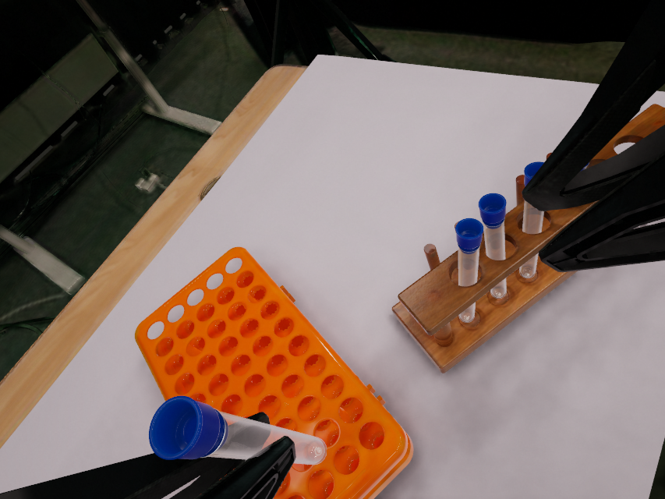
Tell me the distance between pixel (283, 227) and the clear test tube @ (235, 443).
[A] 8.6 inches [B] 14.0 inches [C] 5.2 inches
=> [B] 14.0 inches
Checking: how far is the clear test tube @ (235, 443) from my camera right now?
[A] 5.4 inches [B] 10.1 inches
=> [A] 5.4 inches
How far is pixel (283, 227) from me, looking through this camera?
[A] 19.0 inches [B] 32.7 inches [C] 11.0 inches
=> [A] 19.0 inches
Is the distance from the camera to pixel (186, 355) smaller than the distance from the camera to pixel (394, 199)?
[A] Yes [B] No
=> [A] Yes
